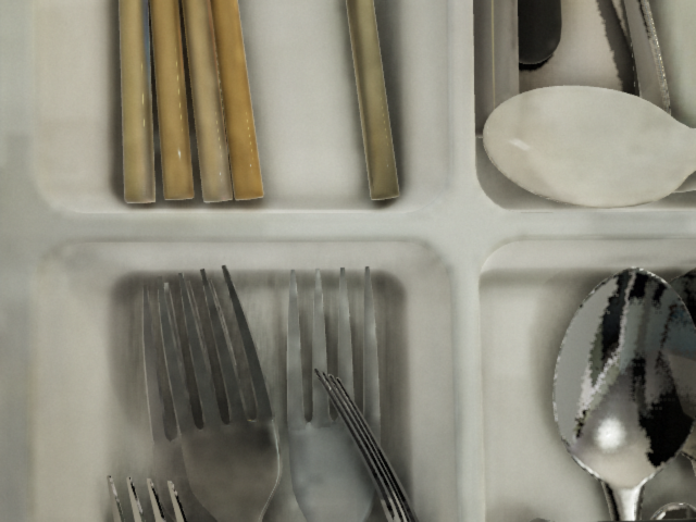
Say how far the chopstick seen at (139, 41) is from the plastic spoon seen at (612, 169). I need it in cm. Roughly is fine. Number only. 12
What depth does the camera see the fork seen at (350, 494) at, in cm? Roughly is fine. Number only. 19
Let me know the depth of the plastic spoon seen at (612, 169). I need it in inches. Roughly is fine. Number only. 7
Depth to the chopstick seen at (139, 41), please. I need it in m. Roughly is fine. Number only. 0.19
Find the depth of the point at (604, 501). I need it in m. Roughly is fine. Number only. 0.19
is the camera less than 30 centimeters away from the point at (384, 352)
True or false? true
